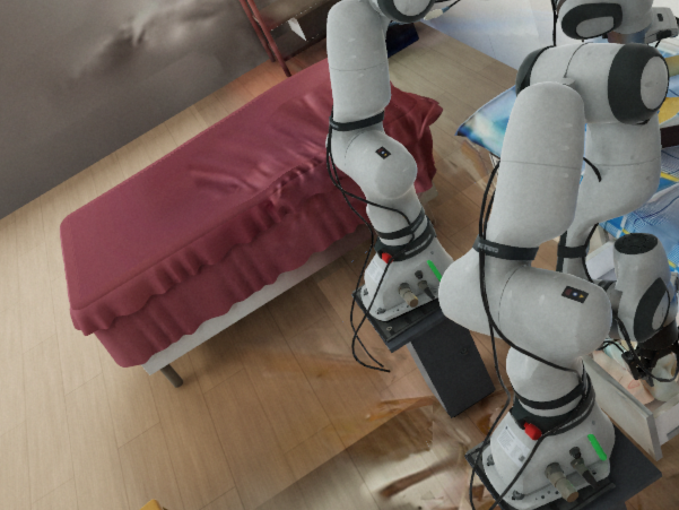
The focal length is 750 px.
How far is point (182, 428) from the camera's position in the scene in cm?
224.0

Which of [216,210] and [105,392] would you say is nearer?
[216,210]

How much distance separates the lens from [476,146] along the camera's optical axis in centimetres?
268.5

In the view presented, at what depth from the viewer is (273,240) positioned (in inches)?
86.08

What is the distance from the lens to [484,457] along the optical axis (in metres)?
1.268

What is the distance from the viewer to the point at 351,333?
2.237 m

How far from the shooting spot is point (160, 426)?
228.3 cm

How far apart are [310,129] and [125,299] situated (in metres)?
0.729

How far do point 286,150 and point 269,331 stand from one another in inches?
22.91

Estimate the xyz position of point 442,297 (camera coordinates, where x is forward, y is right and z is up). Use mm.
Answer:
(1081, 149, -62)

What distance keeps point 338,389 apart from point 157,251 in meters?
0.639

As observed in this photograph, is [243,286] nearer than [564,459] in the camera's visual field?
No

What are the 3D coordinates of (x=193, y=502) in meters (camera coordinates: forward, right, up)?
(2.007, -0.390, -0.664)

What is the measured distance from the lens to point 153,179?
2477mm

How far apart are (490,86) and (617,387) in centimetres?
177.6

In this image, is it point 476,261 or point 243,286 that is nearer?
point 476,261

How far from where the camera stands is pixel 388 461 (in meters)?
1.840

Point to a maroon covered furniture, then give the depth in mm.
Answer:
[240, 230], 2118 mm
